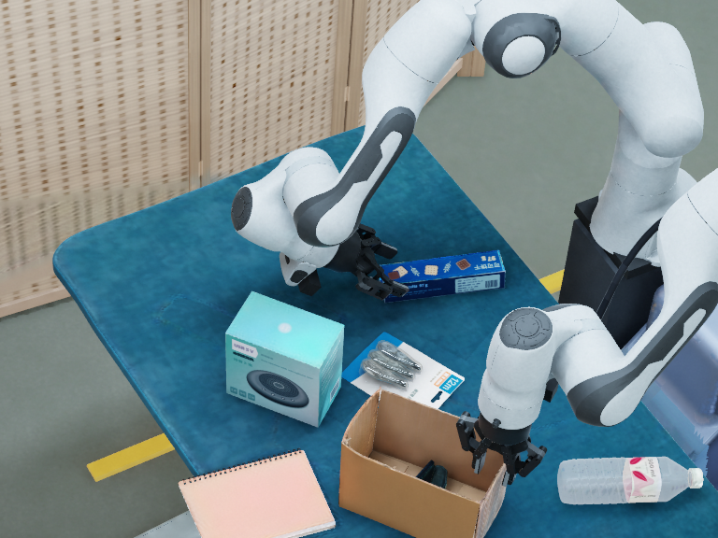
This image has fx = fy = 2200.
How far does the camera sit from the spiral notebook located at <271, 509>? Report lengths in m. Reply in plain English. Close to 3.36 m.
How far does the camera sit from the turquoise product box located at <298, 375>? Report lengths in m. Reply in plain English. Close to 3.39 m.
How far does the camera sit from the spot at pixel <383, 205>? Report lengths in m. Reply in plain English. Close to 3.80 m.
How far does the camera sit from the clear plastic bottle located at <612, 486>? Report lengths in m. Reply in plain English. Close to 3.37 m.
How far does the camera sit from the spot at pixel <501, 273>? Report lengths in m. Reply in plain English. Close to 3.66 m.
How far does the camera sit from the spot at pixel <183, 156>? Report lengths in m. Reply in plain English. Close to 4.36 m.
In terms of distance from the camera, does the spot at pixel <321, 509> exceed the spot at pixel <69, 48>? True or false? false
